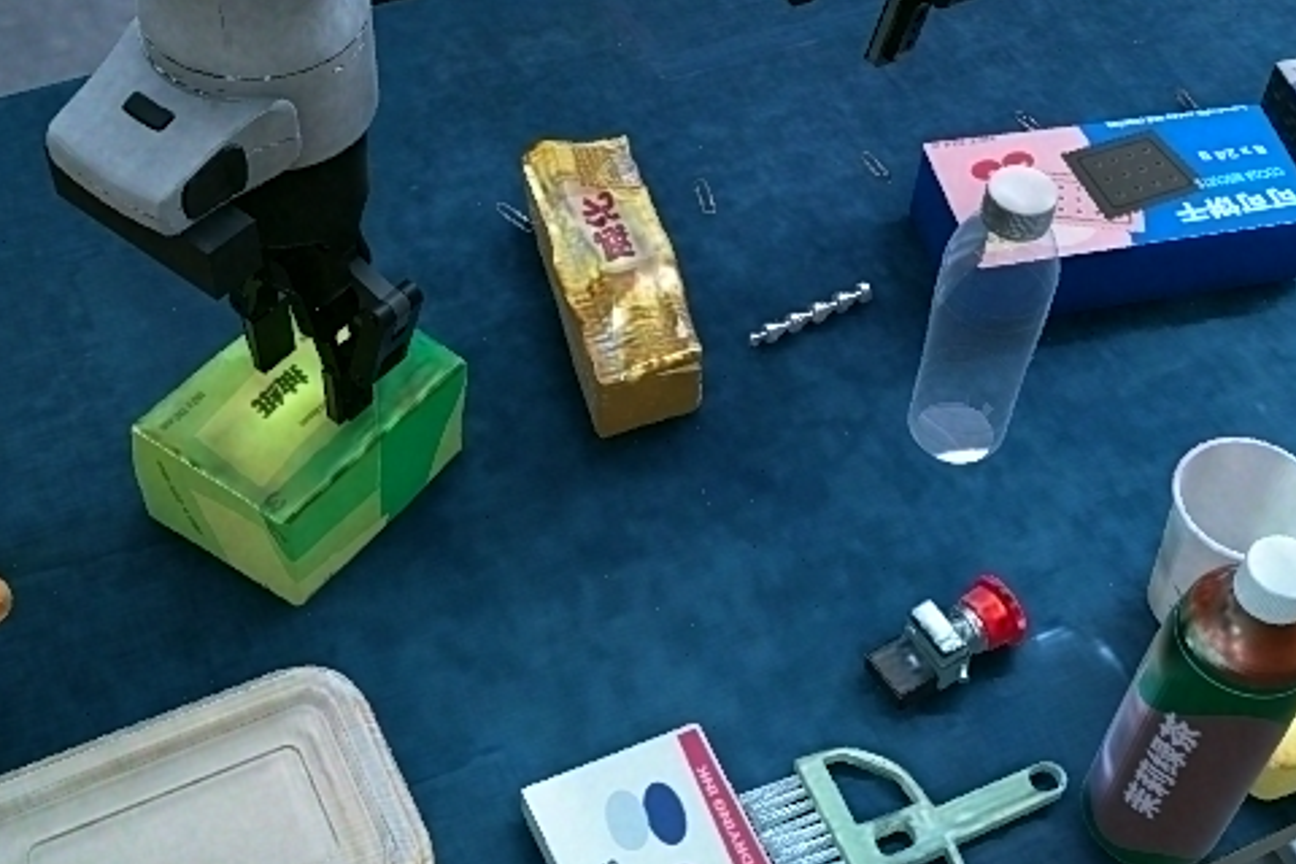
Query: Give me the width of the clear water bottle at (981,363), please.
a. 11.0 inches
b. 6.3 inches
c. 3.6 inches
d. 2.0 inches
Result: d. 2.0 inches
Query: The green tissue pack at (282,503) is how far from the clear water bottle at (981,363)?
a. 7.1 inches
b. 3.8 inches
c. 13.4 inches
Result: c. 13.4 inches
